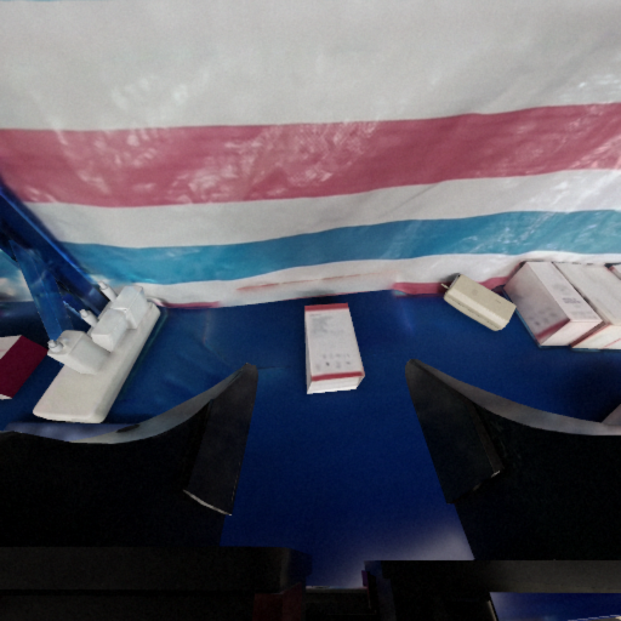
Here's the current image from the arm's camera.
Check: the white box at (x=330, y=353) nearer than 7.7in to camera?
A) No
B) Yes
A)
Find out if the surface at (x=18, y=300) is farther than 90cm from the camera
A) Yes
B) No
B)
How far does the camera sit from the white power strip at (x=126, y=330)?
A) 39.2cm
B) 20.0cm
A)
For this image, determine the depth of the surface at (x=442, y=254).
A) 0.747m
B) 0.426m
B)
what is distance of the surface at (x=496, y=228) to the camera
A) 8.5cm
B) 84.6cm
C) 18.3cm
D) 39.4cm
D)
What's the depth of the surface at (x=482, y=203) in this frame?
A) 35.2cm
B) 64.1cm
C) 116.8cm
A)
